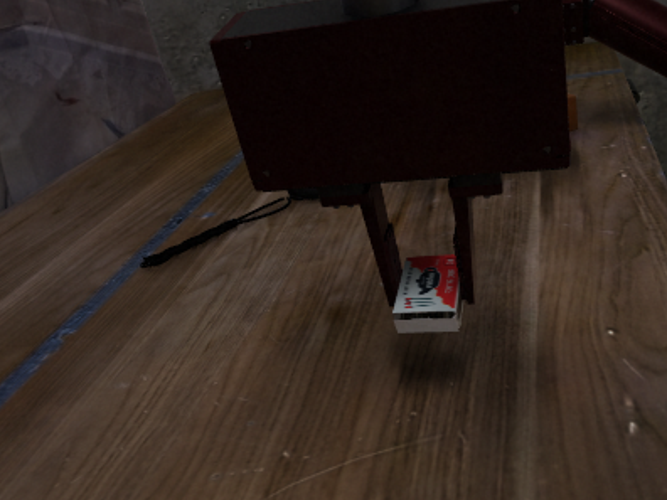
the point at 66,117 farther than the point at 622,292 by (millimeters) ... 549
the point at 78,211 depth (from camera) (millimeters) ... 895
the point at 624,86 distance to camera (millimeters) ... 973
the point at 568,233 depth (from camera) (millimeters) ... 614
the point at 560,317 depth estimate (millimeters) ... 501
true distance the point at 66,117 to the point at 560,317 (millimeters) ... 794
